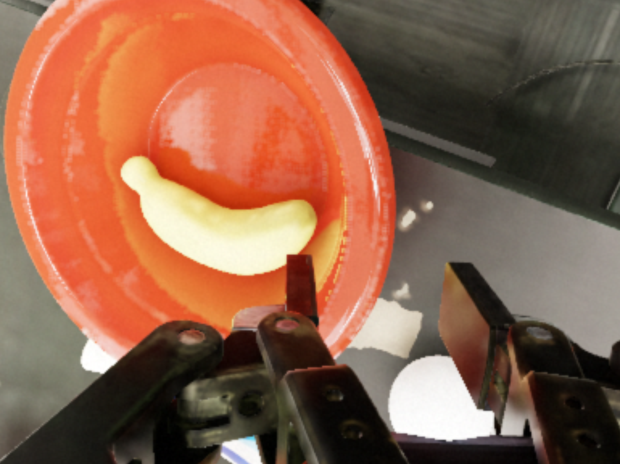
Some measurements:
The gripper is lined up with the spot at pixel x=41, y=28 once it moves 12.1 centimeters left and 6.7 centimeters up.
The gripper's remaining advance to be level with the yellow banana near x=248, y=244 is 8.1 centimeters.
Counting only the direction the gripper points, the spot at pixel x=446, y=245 is ahead of the jaw tips by 7.4 centimeters.
With the gripper as reference, the yellow banana near x=248, y=244 sits to the left.
